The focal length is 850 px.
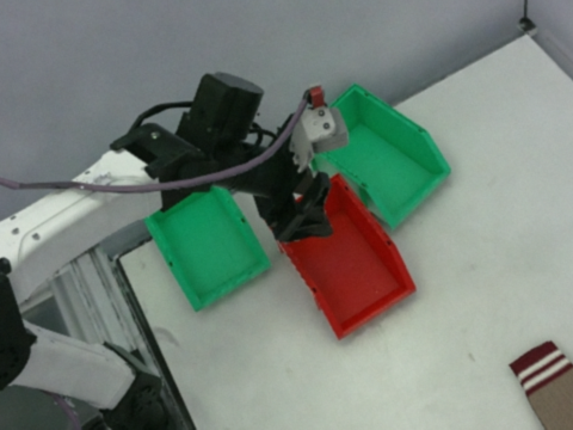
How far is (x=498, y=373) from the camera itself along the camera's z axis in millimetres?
1043

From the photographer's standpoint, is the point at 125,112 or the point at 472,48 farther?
the point at 472,48

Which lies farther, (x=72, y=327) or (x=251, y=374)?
(x=72, y=327)

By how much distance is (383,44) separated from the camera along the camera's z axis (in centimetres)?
123.0

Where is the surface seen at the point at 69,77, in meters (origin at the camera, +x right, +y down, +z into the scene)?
(-0.258, -0.164, 1.019)

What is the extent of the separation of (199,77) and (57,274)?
15.09 inches

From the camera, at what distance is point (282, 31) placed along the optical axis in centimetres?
112.1

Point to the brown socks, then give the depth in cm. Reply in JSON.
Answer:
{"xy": [552, 379], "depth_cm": 101.4}

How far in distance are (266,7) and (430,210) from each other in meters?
0.36

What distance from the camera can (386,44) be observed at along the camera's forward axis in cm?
123.3

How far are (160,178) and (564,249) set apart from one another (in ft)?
1.85

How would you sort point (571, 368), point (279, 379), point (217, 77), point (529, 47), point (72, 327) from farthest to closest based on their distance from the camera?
point (529, 47) > point (72, 327) > point (279, 379) > point (571, 368) > point (217, 77)

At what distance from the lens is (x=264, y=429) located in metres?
1.07

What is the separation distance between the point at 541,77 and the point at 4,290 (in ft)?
2.81

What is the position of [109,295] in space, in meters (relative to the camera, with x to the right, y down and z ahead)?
(-0.255, 0.116, 1.232)

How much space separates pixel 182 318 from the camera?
117.5 cm

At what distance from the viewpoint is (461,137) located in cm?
123.2

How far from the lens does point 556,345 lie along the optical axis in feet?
3.43
